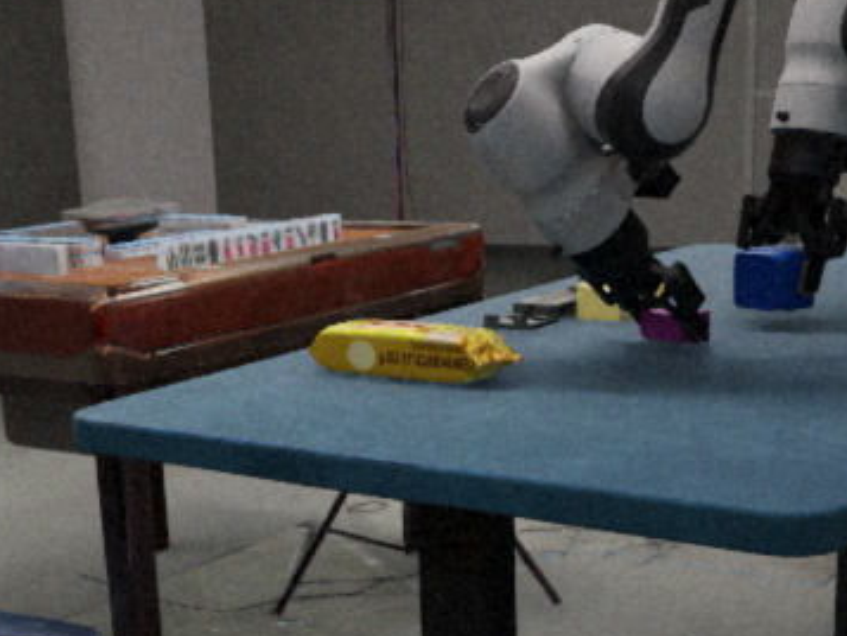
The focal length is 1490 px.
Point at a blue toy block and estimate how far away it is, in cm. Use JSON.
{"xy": [767, 274], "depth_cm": 157.0}
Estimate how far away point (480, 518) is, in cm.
123.6
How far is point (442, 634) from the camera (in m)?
1.290
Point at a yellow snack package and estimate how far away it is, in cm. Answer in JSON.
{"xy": [378, 350], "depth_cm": 144.1}
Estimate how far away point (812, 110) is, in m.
1.545
